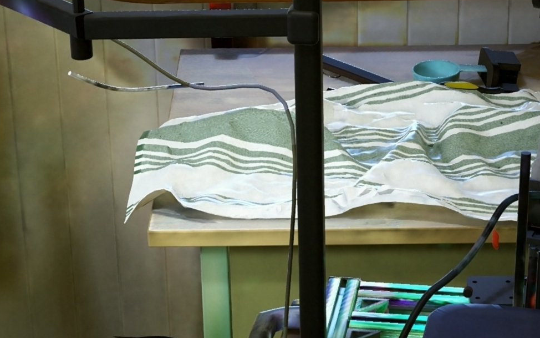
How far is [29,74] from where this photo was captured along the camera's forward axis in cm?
289.3

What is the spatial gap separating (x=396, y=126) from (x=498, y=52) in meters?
0.240

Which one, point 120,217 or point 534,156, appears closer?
point 534,156

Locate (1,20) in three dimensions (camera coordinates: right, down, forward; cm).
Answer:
(-43.8, -24.2, 285.4)

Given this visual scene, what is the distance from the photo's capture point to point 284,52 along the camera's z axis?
109.64 inches

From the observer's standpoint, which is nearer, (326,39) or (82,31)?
(82,31)

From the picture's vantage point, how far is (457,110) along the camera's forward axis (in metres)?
2.462

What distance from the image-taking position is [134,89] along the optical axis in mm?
1902

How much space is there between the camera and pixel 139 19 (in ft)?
5.620

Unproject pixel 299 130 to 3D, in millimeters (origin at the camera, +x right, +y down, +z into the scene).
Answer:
(29, -39, 1762)

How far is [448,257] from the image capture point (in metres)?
2.261

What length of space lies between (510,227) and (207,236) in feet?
1.258

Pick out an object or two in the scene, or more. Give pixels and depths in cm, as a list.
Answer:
- long black bar [368,80]: 262.2 cm

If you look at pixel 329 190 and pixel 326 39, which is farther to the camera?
pixel 326 39

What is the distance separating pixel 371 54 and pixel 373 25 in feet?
0.310

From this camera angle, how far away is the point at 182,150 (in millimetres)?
2404

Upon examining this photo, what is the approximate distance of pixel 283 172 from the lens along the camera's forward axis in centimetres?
236.1

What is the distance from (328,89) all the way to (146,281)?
2.052ft
